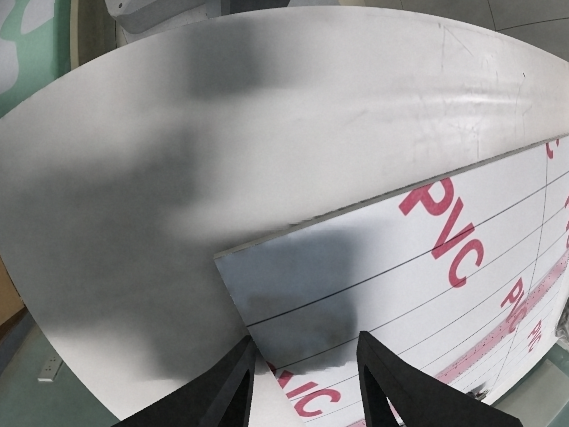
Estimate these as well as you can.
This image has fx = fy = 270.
1. Give the depth of the pink plastic ruler at x=517, y=313 relative to the camera. Measure in millimeters.
The pink plastic ruler at x=517, y=313 sits about 148 millimeters away.
2. Okay, how far behind the surface at x=403, y=77 does the surface at x=541, y=348 sit, in millimeters?
The gap is 147 millimeters.
3. If I'm looking through this camera, how far away is the surface at x=101, y=328, in millimeters?
Maybe 90 millimeters.
4. Which would the camera see as farther away: the surface at x=48, y=360 or the surface at x=241, y=386?
That would be the surface at x=48, y=360.
